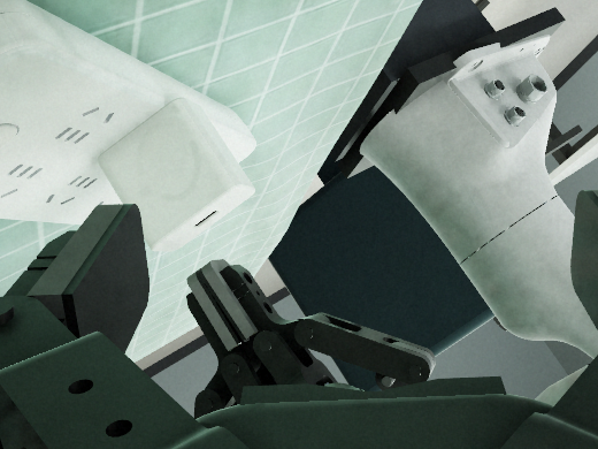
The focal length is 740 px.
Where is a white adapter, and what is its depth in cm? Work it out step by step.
Position in the image: (173, 143)
Edges: (140, 124), (208, 226)
Size in pixels = √((208 - 140)² + (226 - 124)²) = 123 px
Actual size ≈ 5.6 cm
Distance = focal length × actual size / size in pixels = 740 × 5.6 / 123 = 33.7 cm
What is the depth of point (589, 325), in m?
0.604
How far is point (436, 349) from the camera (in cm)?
129.8
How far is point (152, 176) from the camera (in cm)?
33.1
